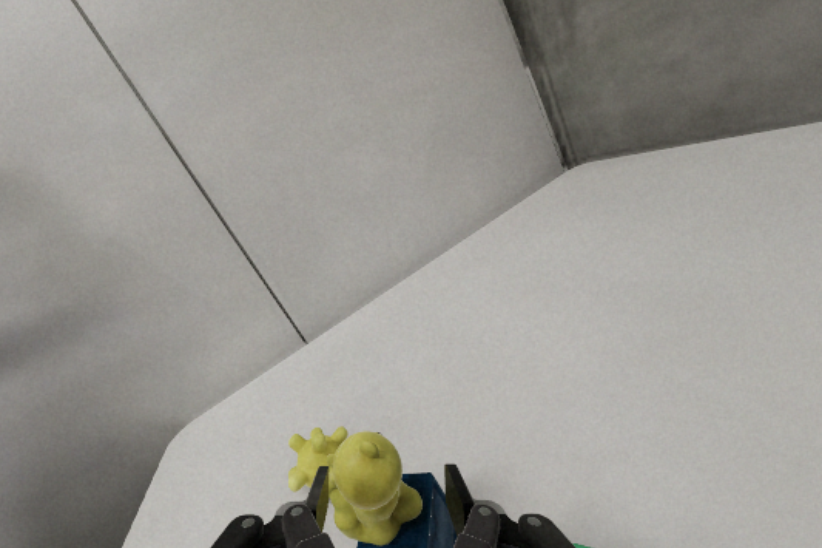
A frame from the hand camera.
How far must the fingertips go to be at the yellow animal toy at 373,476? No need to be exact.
Close to 1 cm.
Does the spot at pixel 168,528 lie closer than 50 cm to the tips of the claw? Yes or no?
yes
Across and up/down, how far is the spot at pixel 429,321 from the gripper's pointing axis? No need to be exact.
Aligning the claw with the spot at pixel 429,321 in the tool frame takes 9 cm right and 6 cm up.
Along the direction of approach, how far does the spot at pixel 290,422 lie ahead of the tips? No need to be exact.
31 cm more.
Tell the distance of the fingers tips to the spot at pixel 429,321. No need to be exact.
Looks like 37 cm.
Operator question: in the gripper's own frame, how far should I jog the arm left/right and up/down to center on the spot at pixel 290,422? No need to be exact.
The sideways and vertical offset from the gripper's axis to the spot at pixel 290,422 is 14 cm left and 9 cm down.
